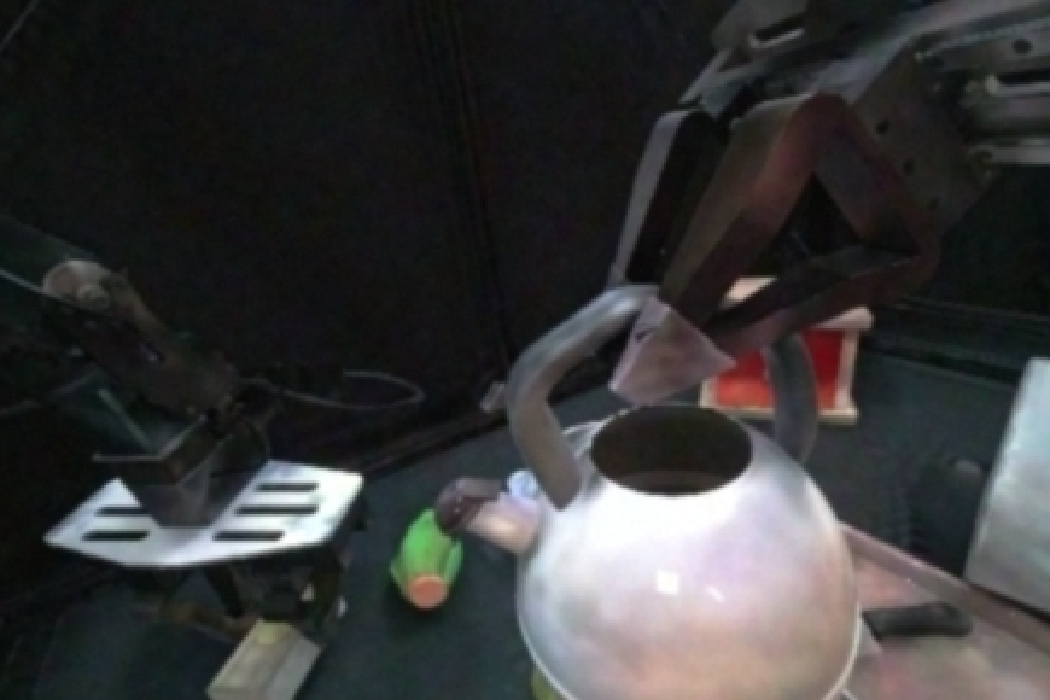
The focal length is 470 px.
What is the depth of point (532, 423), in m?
0.134
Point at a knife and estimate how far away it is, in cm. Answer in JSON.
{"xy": [945, 616], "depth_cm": 26.3}
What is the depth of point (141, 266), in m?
0.339
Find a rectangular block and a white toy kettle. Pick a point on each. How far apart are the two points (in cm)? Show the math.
Rectangular block: pixel (276, 669), depth ≈ 25.8 cm
White toy kettle: pixel (677, 648), depth ≈ 12.3 cm
Difference across the image ≈ 20.9 cm
Depth difference = 25.8 - 12.3 = 13.5 cm
Straight-line distance = √(difference across the image² + depth difference²) = √(20.9² + 13.5²) = 24.9 cm
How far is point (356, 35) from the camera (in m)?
0.371
